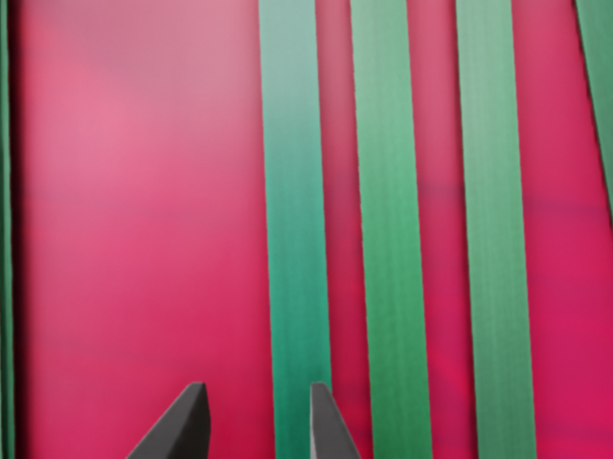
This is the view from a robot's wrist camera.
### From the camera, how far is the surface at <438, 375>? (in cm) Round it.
13

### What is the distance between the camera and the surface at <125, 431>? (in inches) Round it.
5

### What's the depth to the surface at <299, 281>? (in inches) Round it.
5

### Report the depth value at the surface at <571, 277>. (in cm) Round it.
13

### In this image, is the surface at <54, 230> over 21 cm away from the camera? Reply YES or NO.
NO

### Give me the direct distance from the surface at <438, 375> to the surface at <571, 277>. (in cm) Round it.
5

